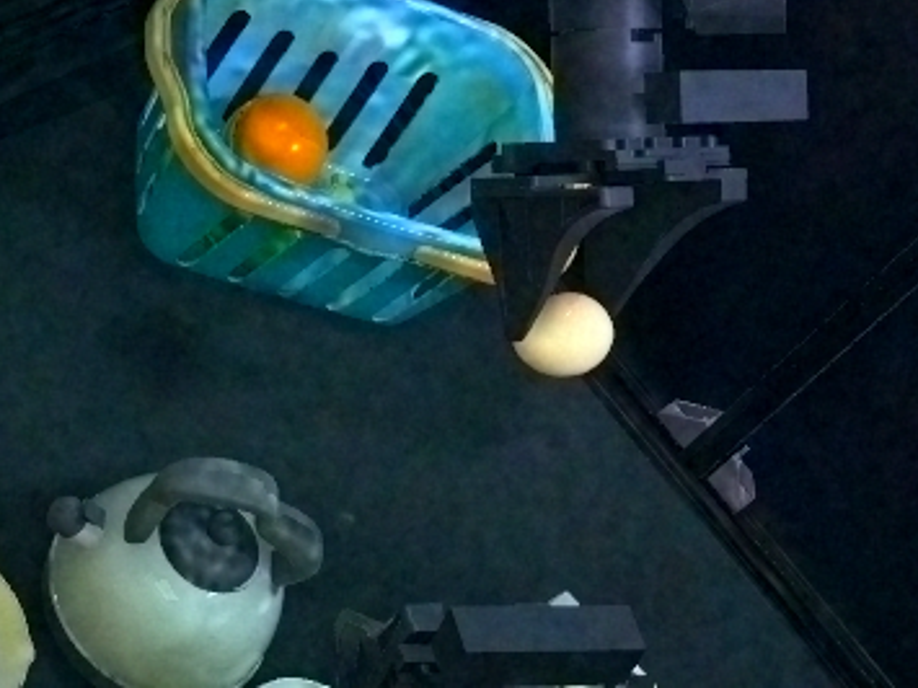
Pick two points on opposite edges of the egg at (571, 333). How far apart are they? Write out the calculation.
Physical span ≈ 4.6 cm
Edges: (540, 372), (597, 303)
Span in the image = sqrt((597 - 540)^2 + (372 - 303)^2) = 89 px
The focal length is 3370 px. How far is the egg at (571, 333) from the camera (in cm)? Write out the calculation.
Depth = focal length * physical span / span in the image = 3370 * 4.6 / 89 = 174.2 cm
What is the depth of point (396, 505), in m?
1.927
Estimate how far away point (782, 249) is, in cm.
200.7
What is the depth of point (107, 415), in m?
1.840
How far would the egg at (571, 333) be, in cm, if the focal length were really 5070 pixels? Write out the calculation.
Depth = focal length * physical span / span in the image = 5070 * 4.6 / 89 = 262.0 cm
